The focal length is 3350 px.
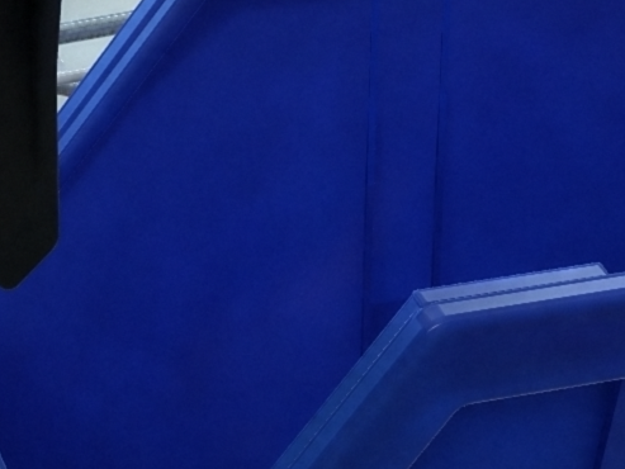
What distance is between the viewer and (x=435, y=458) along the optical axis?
0.60 meters

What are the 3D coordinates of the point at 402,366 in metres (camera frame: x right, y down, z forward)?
(0.015, 0.023, 0.577)

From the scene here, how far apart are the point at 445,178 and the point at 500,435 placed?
12.4 cm

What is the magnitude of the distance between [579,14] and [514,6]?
16 millimetres

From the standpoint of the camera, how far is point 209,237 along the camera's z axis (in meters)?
0.71

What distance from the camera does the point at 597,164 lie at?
732mm

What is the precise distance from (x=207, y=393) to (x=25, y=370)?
42mm

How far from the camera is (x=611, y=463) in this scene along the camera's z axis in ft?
2.02

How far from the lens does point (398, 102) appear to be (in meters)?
0.71

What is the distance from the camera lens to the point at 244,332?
0.72 metres

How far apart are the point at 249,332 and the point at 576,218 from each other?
0.254 feet

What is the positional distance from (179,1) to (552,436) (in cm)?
12.6

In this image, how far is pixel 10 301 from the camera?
699 mm

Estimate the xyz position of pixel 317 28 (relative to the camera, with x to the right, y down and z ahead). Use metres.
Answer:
(0.001, -0.043, 0.692)

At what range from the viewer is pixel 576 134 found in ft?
2.38

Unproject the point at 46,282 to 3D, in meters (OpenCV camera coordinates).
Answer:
(-0.055, 0.010, 0.698)

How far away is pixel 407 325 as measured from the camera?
0.58 m
